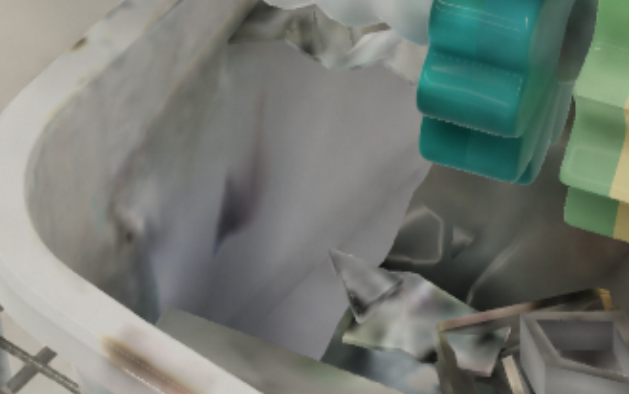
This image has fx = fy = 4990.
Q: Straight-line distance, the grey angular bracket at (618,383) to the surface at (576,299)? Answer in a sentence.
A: That's roughly 0.04 metres.
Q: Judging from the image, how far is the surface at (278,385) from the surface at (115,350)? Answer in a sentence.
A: They're about 0.05 metres apart.
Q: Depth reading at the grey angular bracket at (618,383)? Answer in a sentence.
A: I'd estimate 1.39 metres.
